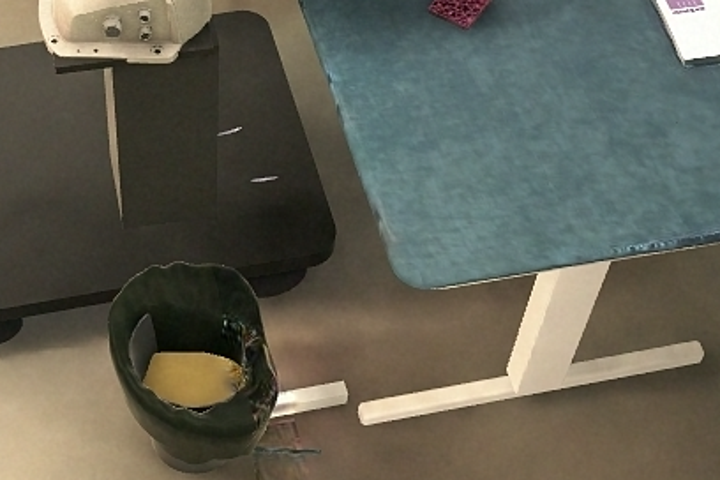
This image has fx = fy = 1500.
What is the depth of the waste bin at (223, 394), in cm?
224.3
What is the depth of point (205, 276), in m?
2.22
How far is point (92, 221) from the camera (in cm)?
246.4
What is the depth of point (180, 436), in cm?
212.1
